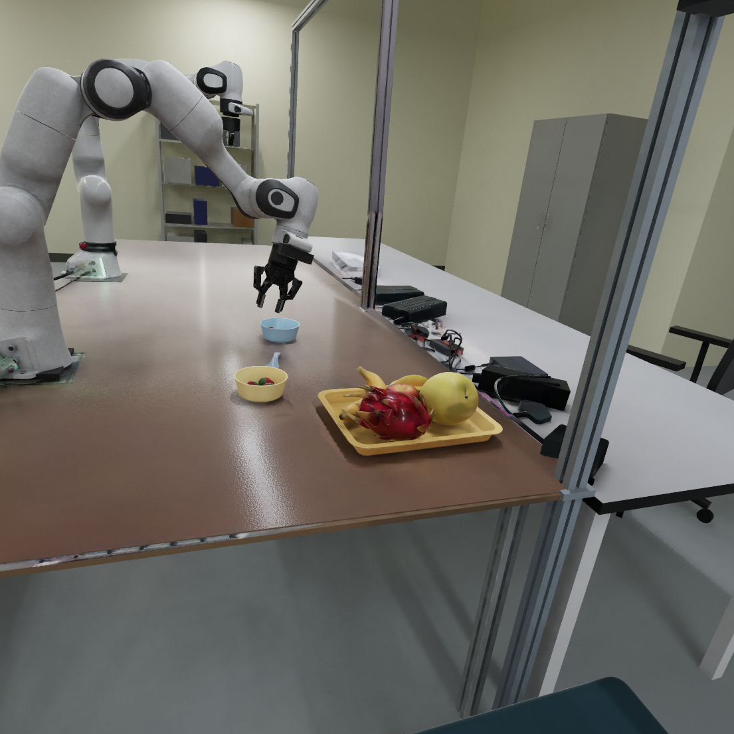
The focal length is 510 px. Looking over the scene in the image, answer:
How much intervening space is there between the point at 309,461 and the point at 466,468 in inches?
11.40

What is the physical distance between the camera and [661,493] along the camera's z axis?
940 millimetres

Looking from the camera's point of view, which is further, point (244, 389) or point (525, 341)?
point (525, 341)

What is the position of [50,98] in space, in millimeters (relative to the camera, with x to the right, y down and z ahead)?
(-609, -515, 970)

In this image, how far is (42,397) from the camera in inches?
41.12

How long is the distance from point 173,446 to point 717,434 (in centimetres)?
122.0

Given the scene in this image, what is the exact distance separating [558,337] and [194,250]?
2.018 m

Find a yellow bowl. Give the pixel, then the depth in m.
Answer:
(240, 380), 1.155 m

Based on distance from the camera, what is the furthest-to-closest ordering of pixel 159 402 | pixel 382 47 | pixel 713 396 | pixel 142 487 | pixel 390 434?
pixel 382 47, pixel 713 396, pixel 159 402, pixel 390 434, pixel 142 487

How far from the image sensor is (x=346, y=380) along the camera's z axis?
128.0cm

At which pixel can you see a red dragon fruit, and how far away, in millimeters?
(392, 421), 946 millimeters

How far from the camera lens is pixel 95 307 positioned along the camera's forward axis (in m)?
1.661

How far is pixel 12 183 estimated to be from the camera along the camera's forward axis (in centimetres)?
103.9

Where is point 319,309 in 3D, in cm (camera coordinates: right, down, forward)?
(-17.9, -21.3, 189.0)

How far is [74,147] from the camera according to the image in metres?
1.853

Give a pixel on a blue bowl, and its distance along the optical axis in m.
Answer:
(283,332), 1.477 m

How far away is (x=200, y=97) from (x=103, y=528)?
2.954ft

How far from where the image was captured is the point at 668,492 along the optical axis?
3.106ft

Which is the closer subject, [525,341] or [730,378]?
[525,341]

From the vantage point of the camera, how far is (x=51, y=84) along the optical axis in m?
0.968
